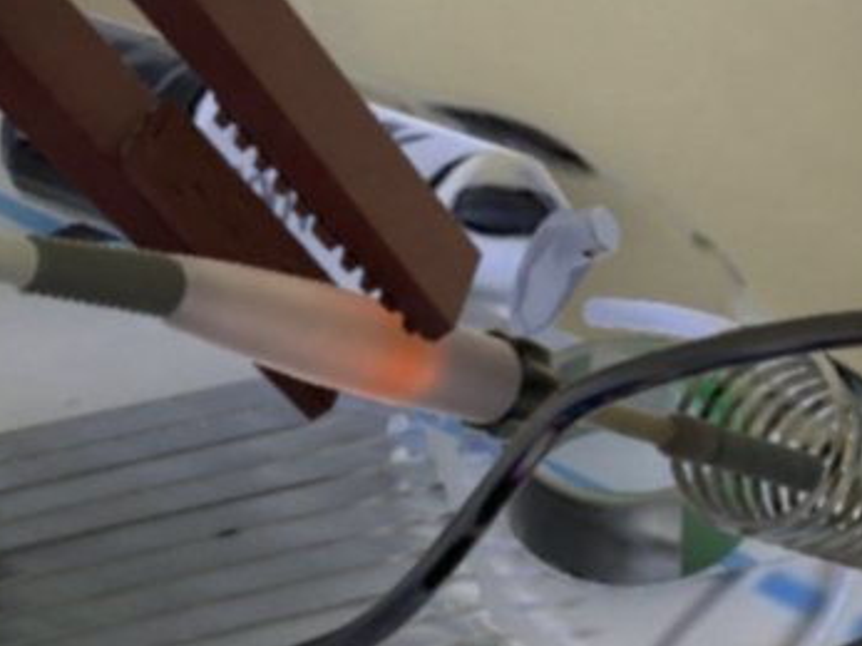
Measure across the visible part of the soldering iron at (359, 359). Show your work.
Real span ≈ 1.3 cm
Endpoints: (350, 392), (377, 303)
Span in the image = √((377 − 350)² + (392 − 303)²) = 93 px
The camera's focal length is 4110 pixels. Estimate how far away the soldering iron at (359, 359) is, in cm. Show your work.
Distance from the camera = focal length × real span ÷ span in the image = 4110 × 1.3 ÷ 93 = 57.5 cm
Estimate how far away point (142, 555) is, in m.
0.728
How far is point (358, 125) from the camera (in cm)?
55.5
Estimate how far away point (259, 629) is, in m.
0.713
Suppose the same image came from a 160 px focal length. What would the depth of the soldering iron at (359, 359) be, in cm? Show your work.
Distance from the camera = focal length × real span ÷ span in the image = 160 × 1.3 ÷ 93 = 2.2 cm
